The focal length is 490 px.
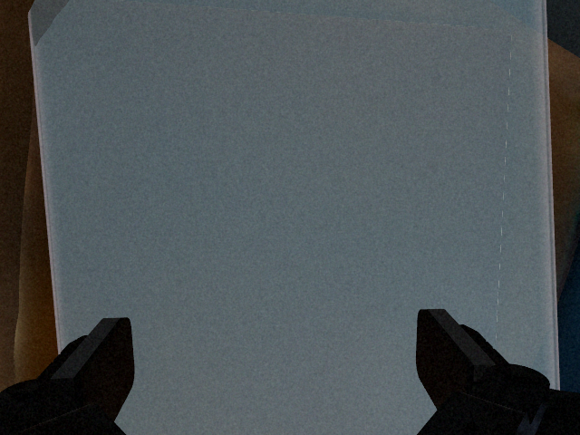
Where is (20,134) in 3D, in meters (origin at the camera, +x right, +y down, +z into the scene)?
(-0.090, -0.028, 0.162)

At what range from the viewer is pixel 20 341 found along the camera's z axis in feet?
0.547

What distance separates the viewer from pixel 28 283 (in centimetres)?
16.6

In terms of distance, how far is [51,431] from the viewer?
77 millimetres

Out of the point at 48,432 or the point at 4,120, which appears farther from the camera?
the point at 4,120

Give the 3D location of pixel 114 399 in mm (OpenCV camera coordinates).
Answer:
(-46, 48, 127)

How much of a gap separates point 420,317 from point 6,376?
5.54 inches

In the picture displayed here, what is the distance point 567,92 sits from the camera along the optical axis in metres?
0.175

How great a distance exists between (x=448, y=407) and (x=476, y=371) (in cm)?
3.0

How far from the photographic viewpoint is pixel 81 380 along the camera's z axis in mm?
106

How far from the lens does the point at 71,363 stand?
112mm

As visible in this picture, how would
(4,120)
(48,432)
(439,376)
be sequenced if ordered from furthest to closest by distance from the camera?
(4,120) → (439,376) → (48,432)

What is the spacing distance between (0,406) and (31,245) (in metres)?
0.083

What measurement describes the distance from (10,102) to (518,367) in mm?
166

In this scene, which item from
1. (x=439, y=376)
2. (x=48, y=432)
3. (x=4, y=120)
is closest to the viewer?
(x=48, y=432)

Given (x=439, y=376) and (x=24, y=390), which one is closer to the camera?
(x=24, y=390)

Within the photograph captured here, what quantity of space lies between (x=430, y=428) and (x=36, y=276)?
14.1cm

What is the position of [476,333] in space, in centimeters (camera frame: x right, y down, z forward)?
(5.1, 3.2, 13.4)

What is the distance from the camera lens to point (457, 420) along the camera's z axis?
0.079 meters

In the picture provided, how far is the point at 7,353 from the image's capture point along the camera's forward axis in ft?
0.546

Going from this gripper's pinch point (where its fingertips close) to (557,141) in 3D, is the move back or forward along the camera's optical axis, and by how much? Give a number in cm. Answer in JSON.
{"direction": "forward", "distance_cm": 2.3}

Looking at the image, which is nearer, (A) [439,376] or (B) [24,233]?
(A) [439,376]

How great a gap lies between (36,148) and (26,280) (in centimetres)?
4.5

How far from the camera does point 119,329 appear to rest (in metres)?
0.132

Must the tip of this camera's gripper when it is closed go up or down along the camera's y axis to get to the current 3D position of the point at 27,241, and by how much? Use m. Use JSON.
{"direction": "up", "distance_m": 0.028}

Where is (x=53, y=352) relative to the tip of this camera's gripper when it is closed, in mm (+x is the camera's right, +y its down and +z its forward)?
(-77, 10, 15)

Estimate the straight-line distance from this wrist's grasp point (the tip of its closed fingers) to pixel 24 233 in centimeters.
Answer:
9.2
